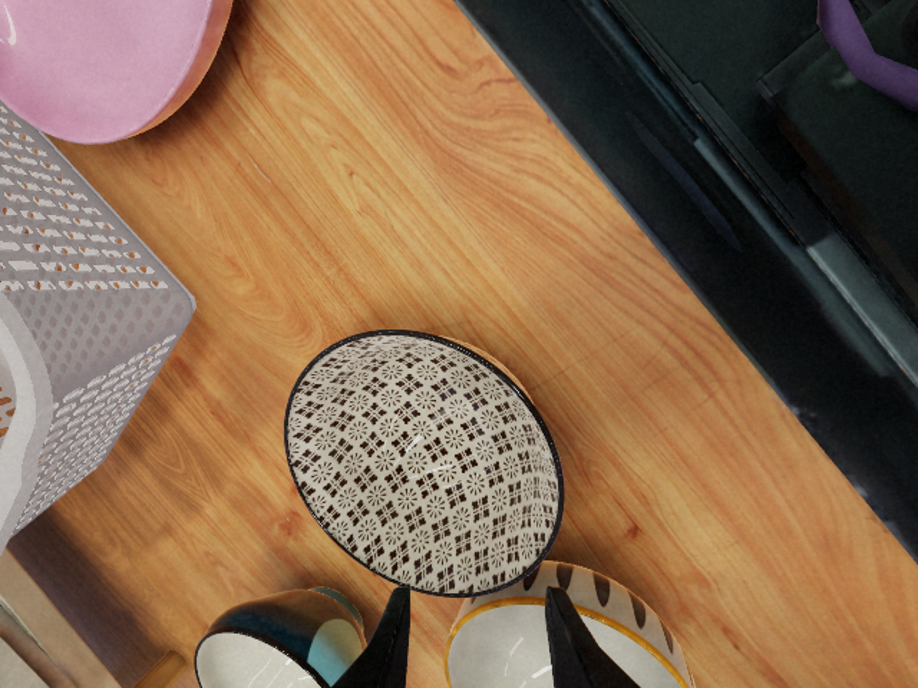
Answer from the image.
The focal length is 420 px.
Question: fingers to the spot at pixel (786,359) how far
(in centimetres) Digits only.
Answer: 15.9

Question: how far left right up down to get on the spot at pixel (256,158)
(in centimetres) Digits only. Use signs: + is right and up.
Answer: (-11.0, 18.3)

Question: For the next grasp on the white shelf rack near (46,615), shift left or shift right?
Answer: left

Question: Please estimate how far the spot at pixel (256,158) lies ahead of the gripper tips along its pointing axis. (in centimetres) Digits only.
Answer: 8.5

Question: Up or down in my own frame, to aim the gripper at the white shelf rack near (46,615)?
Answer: down

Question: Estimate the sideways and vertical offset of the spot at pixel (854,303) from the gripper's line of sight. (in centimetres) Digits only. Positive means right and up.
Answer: (13.7, 10.4)

